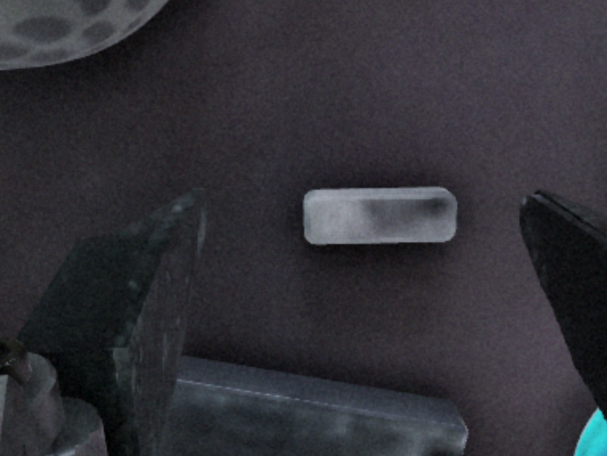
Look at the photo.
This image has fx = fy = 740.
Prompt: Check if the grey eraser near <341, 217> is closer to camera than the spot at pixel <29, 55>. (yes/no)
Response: No.

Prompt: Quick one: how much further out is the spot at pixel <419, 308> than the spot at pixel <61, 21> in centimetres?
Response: About 7.3 centimetres.

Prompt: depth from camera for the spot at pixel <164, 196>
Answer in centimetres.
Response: About 20.3 centimetres.

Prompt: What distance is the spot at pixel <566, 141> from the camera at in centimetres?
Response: About 20.0 centimetres.

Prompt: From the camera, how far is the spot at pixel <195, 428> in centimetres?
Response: About 19.5 centimetres.

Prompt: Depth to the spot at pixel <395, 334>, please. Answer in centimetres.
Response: About 21.0 centimetres.

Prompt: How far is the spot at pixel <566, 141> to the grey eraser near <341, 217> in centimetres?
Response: About 6.5 centimetres.

